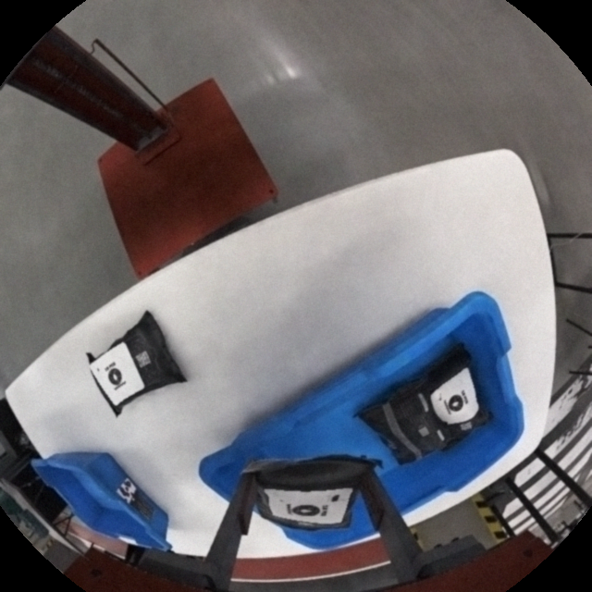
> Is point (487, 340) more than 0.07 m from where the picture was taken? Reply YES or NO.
YES
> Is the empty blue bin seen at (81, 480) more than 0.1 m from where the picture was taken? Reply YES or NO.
YES
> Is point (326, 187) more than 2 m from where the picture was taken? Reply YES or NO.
NO
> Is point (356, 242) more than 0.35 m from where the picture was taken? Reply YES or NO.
NO
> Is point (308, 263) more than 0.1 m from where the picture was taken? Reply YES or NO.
YES
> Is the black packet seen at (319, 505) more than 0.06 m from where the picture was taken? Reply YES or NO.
YES
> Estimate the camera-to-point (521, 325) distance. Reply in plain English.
Seen from the camera, point (521, 325) lies at a depth of 0.241 m.
